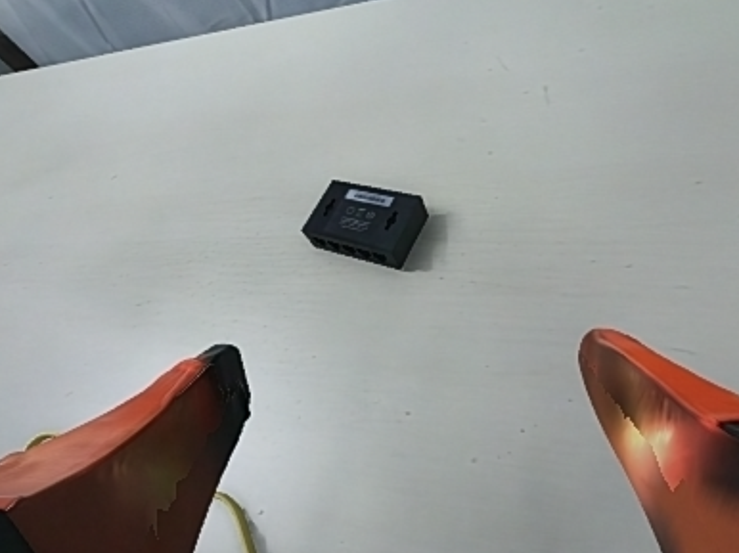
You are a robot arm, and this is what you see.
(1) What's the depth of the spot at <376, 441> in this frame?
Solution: 26.4 centimeters
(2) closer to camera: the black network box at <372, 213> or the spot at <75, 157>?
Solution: the black network box at <372, 213>
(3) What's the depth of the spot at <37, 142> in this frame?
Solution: 64.0 centimeters
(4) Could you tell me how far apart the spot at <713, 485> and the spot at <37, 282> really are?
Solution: 56.1 centimeters
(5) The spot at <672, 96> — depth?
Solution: 32.0 centimeters
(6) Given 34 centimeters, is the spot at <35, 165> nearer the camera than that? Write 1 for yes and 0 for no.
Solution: 0
